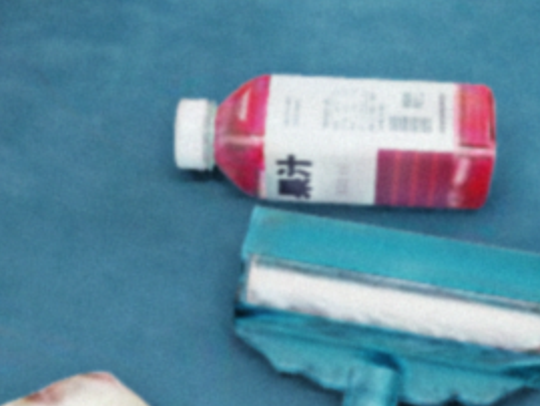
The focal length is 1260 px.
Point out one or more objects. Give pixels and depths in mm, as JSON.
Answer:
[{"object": "red juice bottle", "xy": [328, 155], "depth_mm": 700}, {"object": "teal lint roller", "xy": [312, 300], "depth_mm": 657}]

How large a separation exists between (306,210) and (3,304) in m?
0.181

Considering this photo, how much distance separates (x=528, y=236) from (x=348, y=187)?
0.356 ft

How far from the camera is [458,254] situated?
0.651 meters

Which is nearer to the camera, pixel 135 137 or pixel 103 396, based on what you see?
pixel 103 396

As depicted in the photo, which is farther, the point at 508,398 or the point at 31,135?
the point at 31,135

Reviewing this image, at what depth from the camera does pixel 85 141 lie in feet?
2.541

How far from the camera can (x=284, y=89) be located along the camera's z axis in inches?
28.34

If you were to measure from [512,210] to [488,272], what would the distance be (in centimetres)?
10.1

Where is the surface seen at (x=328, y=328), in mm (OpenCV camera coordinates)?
(30, 66, 656)

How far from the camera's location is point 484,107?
70.9cm

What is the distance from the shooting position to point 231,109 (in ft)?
2.349

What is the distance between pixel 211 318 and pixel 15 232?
0.429ft

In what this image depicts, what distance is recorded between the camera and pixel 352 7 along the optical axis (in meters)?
0.840

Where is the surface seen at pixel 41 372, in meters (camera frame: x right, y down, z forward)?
(-0.123, 0.091, 0.677)

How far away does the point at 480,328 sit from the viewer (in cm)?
64.4

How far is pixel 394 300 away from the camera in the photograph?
649 mm

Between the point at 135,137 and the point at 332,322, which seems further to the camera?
the point at 135,137
